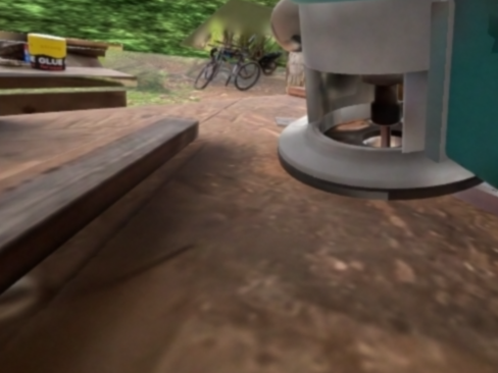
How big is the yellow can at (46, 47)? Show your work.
Physical span ~ 9.8 cm
Opposite edges: (46, 34), (46, 70)
Span in the image = 70 - 34 = 36 px
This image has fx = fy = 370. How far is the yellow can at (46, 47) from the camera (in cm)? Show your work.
Distance = focal length * physical span / span in the image = 370 * 9.8 / 36 = 100.7 cm
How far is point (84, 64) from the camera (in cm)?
119.0
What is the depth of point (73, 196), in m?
0.14
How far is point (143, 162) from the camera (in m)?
0.19
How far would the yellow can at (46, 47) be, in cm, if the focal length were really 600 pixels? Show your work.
Distance = focal length * physical span / span in the image = 600 * 9.8 / 36 = 163.3 cm
